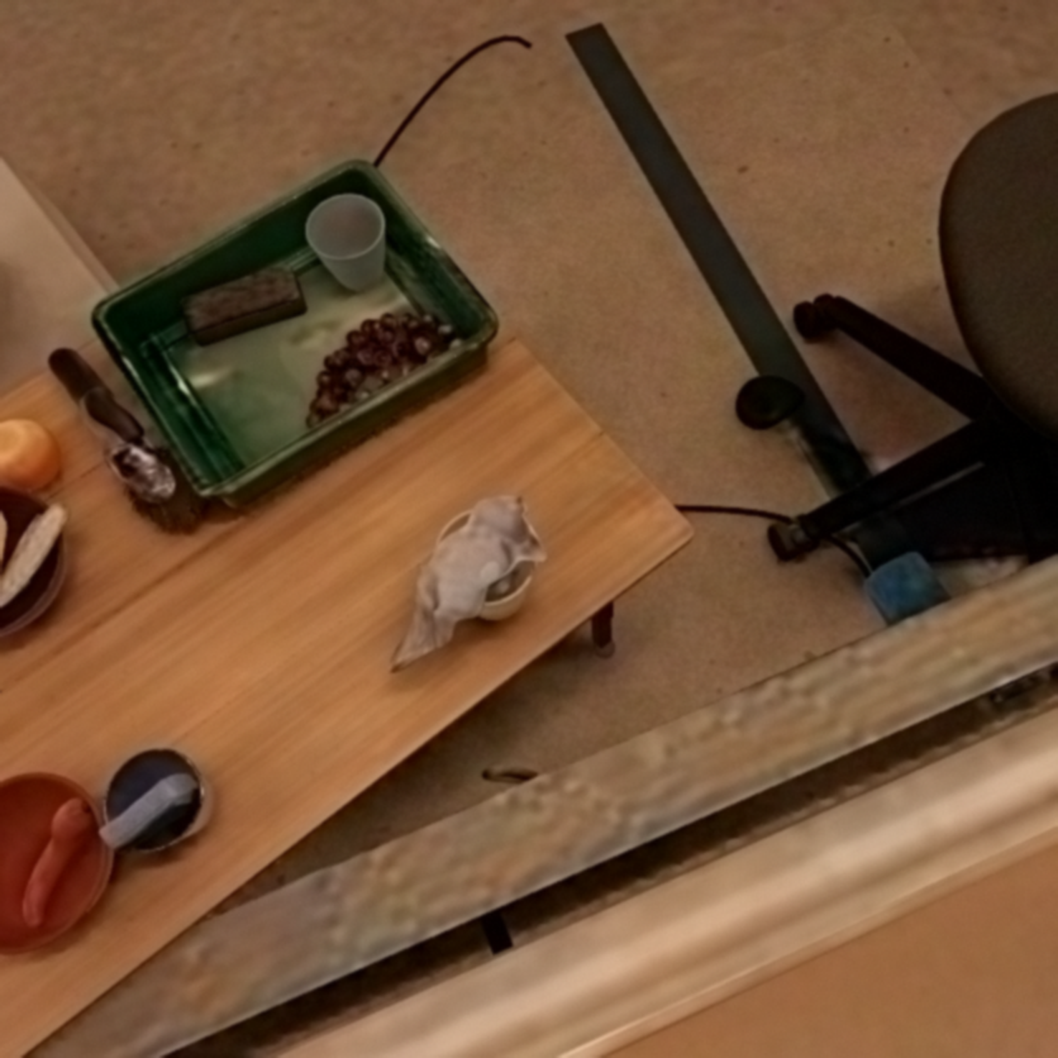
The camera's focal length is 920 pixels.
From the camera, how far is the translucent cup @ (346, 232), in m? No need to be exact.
1.02
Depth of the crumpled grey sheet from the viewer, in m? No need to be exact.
0.80
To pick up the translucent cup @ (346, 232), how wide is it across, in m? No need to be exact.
0.08
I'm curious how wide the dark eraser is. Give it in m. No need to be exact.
0.05
